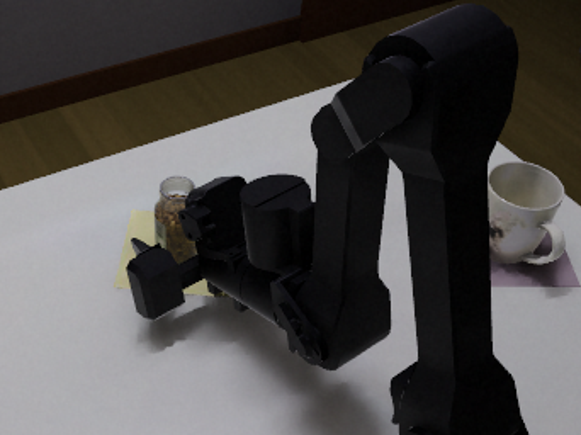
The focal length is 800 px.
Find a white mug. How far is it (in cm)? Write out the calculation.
Location: (518, 196)
Edges: (524, 161), (527, 261)
Size in the image = √((527 − 524)² + (261 − 161)²) = 100 px
Real size ≈ 10.4 cm
Depth = focal length × real size ÷ size in the image = 800 × 10.4 ÷ 100 = 83.2 cm
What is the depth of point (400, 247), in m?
0.87
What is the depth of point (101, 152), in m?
2.14
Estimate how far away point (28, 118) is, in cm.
223.9
